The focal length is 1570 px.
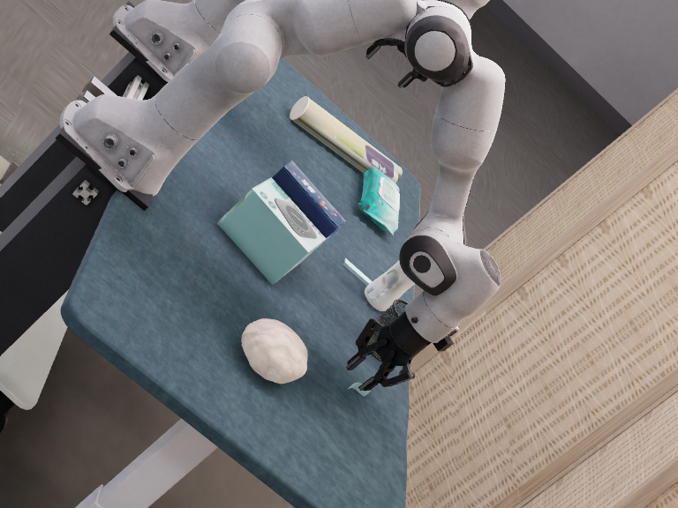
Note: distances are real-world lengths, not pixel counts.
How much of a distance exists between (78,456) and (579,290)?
4.164ft

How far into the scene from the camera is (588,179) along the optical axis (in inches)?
164.15

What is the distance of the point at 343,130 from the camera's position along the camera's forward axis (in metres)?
3.59

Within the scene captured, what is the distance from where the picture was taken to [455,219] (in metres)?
2.85

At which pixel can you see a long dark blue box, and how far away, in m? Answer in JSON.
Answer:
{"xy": [320, 217], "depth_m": 3.013}

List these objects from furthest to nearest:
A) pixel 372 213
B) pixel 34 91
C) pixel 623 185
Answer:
pixel 34 91 → pixel 623 185 → pixel 372 213

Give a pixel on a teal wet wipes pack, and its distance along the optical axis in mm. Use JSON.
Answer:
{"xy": [374, 190], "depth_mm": 3508}

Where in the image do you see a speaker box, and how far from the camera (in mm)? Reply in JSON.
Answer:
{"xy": [262, 210], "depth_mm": 2929}

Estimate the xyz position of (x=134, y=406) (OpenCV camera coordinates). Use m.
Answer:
(-0.489, 0.364, 3.747)

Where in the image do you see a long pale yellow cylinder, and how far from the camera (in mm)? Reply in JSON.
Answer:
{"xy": [351, 146], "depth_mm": 3604}

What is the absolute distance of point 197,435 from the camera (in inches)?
106.64

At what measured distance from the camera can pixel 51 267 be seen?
2.87 m

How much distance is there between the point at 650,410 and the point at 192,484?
1085mm

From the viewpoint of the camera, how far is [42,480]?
3320 mm

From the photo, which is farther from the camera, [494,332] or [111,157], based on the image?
[494,332]

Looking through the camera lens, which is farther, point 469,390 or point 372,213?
point 469,390

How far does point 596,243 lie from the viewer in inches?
150.28

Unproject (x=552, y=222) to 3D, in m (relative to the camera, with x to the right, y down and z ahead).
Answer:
(0.559, -0.082, 4.104)

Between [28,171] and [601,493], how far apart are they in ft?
4.62

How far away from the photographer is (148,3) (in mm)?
3213

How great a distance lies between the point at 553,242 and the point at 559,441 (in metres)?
0.50
